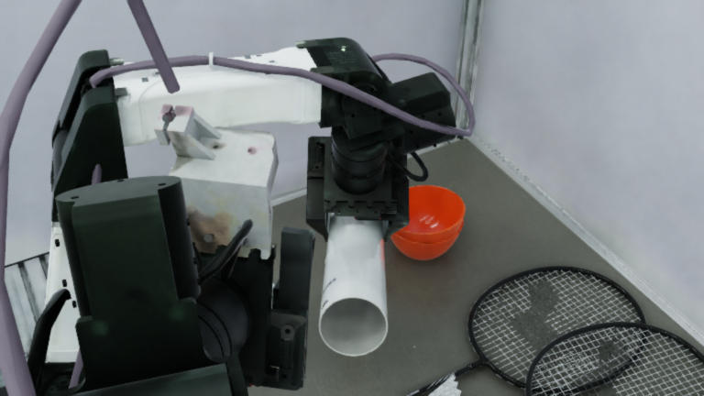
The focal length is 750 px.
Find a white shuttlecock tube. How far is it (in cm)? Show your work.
Location: (362, 294)
Edges: (323, 282), (385, 289)
Span in pixels = √((385 − 323)² + (289 − 282)²) = 62 px
True span ≈ 6.2 cm
Distance = focal length × true span ÷ span in pixels = 750 × 6.2 ÷ 62 = 75.0 cm
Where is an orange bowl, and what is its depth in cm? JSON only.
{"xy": [433, 252], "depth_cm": 107.8}
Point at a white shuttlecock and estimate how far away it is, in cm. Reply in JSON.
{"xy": [447, 386], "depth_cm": 89.1}
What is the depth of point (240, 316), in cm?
42.3
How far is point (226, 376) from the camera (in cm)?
29.7
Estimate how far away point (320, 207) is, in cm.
85.2
